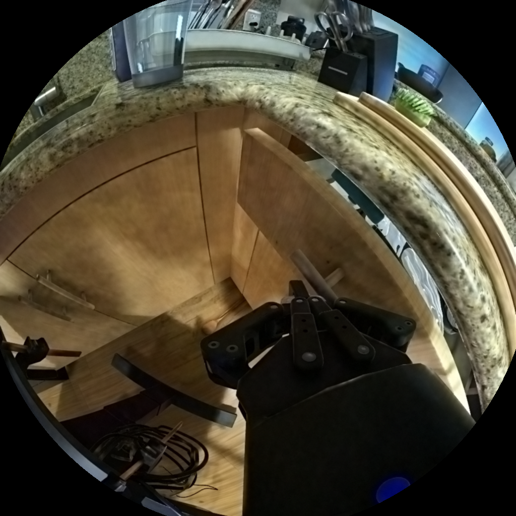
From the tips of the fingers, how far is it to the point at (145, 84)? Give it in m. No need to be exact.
0.31 m.
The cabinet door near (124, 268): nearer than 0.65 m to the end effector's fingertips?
Yes.
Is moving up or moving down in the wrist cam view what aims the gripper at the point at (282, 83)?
Up.
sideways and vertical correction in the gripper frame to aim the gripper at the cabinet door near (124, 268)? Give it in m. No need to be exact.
Left by 0.35 m, down by 0.05 m.
